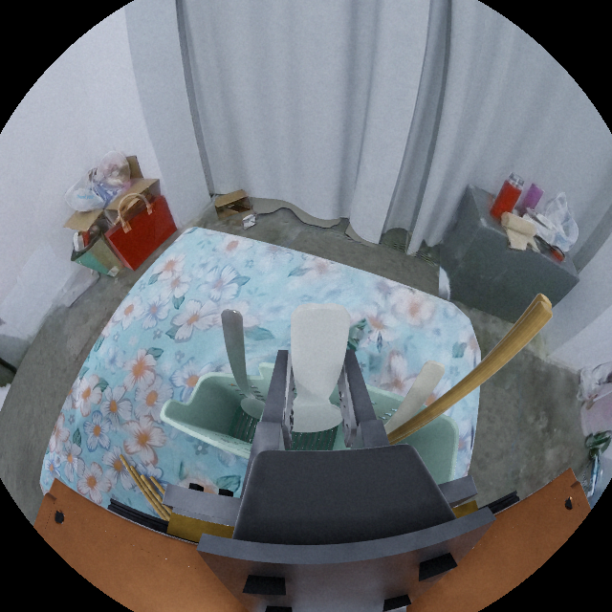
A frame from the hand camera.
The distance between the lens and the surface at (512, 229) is 63.1 centimetres.
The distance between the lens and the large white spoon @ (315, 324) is 8.0 centimetres.
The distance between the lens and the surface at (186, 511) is 3.7 centimetres.
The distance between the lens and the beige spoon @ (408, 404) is 13.4 centimetres.
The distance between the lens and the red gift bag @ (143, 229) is 104.3 centimetres.
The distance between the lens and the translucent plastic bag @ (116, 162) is 83.8 centimetres.
